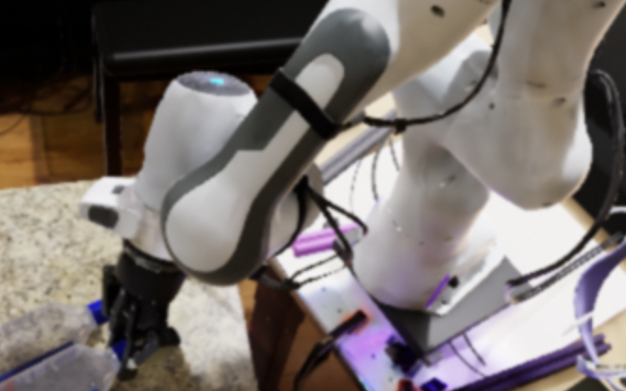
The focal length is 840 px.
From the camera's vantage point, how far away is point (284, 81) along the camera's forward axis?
63.2cm

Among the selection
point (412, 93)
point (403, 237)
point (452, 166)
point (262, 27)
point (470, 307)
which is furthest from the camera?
point (262, 27)

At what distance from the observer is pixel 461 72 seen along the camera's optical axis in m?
0.90

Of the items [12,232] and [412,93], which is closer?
[412,93]

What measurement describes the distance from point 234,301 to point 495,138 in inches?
15.08

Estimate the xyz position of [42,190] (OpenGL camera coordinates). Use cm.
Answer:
(-35.9, 0.7, -109.1)

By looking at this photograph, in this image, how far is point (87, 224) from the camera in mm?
1073

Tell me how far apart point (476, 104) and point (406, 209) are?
19.3 cm

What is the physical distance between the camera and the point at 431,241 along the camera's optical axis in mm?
1052

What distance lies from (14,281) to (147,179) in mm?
327

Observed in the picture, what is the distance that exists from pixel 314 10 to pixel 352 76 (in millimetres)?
1371

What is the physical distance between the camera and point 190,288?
3.432 feet

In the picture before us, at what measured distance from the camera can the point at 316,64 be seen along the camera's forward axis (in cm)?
62.5

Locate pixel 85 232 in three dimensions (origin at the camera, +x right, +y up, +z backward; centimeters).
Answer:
(-29.4, -4.7, -106.6)

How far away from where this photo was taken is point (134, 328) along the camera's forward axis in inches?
34.10

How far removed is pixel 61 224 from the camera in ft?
3.50

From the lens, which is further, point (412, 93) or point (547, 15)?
point (412, 93)

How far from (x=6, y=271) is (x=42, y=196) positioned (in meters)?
0.12

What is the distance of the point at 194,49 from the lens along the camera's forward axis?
1.82 metres

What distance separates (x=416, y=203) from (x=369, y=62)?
0.42 metres

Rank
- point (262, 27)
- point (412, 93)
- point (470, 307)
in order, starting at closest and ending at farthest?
point (412, 93), point (470, 307), point (262, 27)

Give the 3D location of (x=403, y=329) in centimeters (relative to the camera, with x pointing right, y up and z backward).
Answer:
(12.1, -18.3, -115.1)

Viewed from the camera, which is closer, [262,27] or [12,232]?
[12,232]
